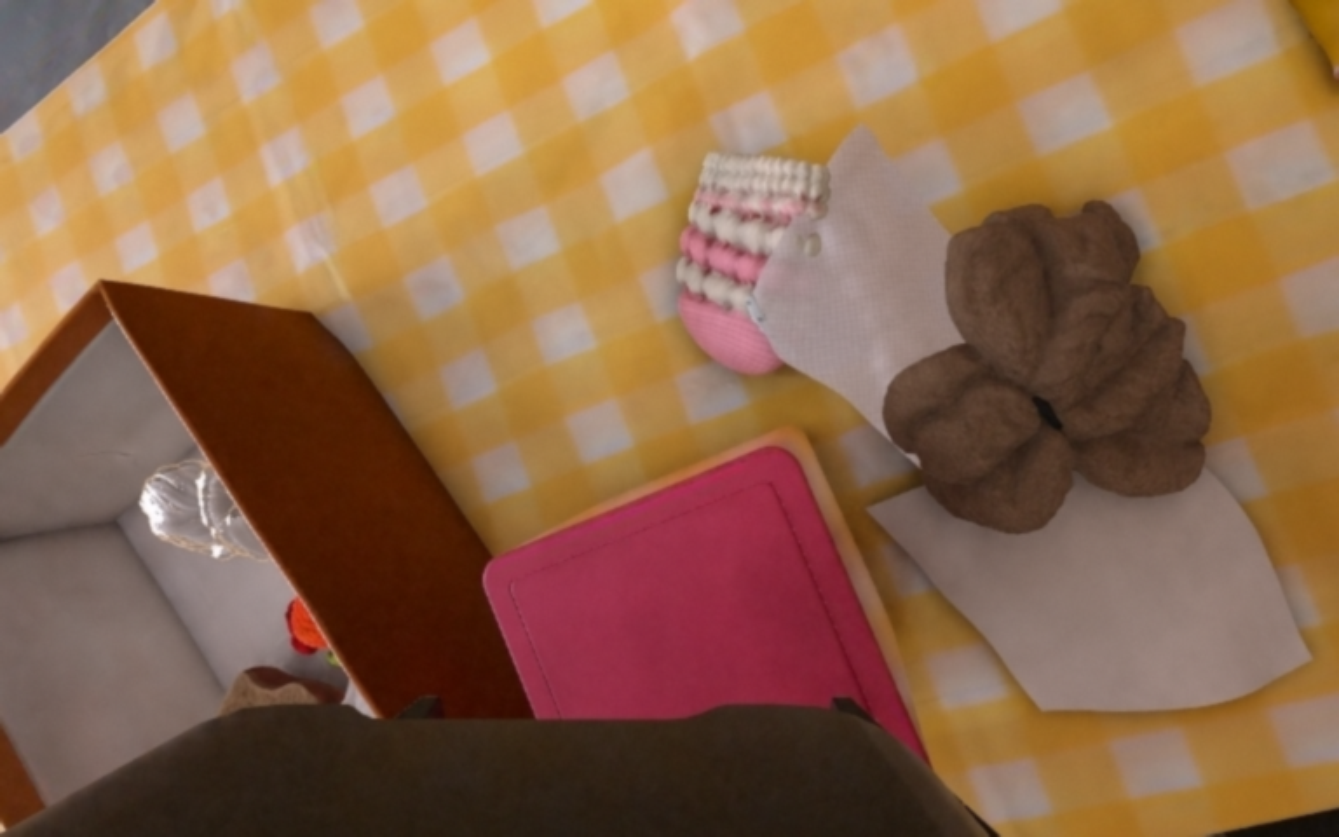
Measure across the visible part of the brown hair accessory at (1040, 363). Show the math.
True span ≈ 11.6 cm
Endpoints: (882, 407), (1185, 324)
Span in pixels = √((1185 − 882)² + (407 − 324)²) = 314 px
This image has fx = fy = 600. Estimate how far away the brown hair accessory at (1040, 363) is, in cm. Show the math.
Distance from the camera = focal length × true span / span in pixels = 600 × 11.6 / 314 = 22.2 cm
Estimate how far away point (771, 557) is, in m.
0.18
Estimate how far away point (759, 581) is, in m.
0.18
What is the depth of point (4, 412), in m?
0.27
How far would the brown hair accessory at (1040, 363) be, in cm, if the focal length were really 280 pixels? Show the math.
Distance from the camera = focal length × true span / span in pixels = 280 × 11.6 / 314 = 10.3 cm
